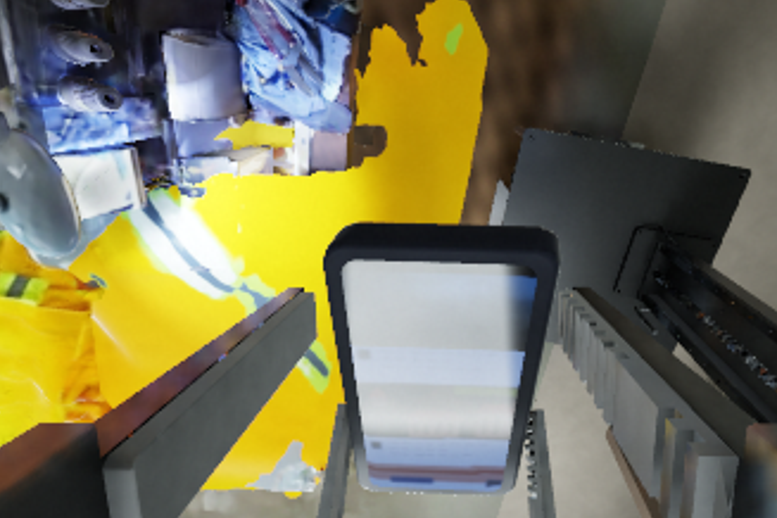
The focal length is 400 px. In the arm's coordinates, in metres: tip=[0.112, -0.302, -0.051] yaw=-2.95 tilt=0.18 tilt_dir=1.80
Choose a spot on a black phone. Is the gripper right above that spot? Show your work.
Black phone: at (405, 329)
Spot straight below the gripper: (441, 247)
Offset right in the image ≈ -0.014 m
Offset up in the image ≈ -0.034 m
Image right, in the arm's axes = (cos(yaw), sin(yaw)) = (cos(-2.95), sin(-2.95)) = (-0.982, -0.190)
Image up, in the arm's axes = (-sin(yaw), cos(yaw)) = (0.190, -0.982)
Move = offset right × image right + offset up × image up = -0.014 × (-0.982, -0.190) + (-0.034) × (0.190, -0.982) = (0.007, 0.036) m
New position = tip + move = (0.112, -0.302) + (0.007, 0.036) = (0.119, -0.266) m
Length of the move = √(0.007² + 0.036²) = 0.037 m
Lined up (within 0.02 m)? 0.037 ≥ 0.02, so no
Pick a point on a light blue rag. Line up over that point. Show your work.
Light blue rag: at (274, 103)
Spot straight below the gripper: (441, 247)
Offset right in the image ≈ -0.191 m
Offset up in the image ≈ 0.033 m
Image right, in the arm's axes = (cos(yaw), sin(yaw)) = (cos(-2.95), sin(-2.95)) = (-0.982, -0.190)
Image up, in the arm's axes = (-sin(yaw), cos(yaw)) = (0.190, -0.982)
Move = offset right × image right + offset up × image up = -0.191 × (-0.982, -0.190) + 0.033 × (0.190, -0.982) = (0.194, 0.004) m
New position = tip + move = (0.112, -0.302) + (0.194, 0.004) = (0.306, -0.298) m
Length of the move = √(0.194² + 0.004²) = 0.194 m
Lined up before moving (within 0.02 m)? 0.194 ≥ 0.02, so no
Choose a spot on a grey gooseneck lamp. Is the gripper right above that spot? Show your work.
Grey gooseneck lamp: at (27, 193)
Spot straight below the gripper: (441, 247)
Offset right in the image ≈ -0.232 m
Offset up in the image ≈ -0.005 m (as if seen from straight overhead; perspective puts the point's pixel above the landing spot)
Image right, in the arm's axes = (cos(yaw), sin(yaw)) = (cos(-2.95), sin(-2.95)) = (-0.982, -0.190)
Image up, in the arm's axes = (-sin(yaw), cos(yaw)) = (0.190, -0.982)
Move = offset right × image right + offset up × image up = -0.232 × (-0.982, -0.190) + (-0.005) × (0.190, -0.982) = (0.227, 0.049) m
New position = tip + move = (0.112, -0.302) + (0.227, 0.049) = (0.339, -0.253) m
Length of the move = √(0.227² + 0.049²) = 0.232 m
Lined up (within 0.02 m)? 0.232 ≥ 0.02, so no
